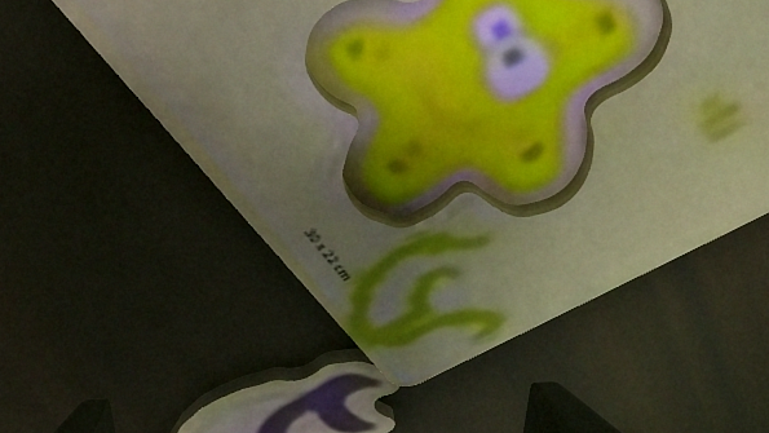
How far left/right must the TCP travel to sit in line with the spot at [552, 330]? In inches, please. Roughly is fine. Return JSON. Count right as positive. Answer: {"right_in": 2}
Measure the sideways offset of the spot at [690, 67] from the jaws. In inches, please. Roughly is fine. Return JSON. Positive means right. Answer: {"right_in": 2}
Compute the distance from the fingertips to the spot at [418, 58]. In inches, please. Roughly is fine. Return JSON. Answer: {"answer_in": 2}
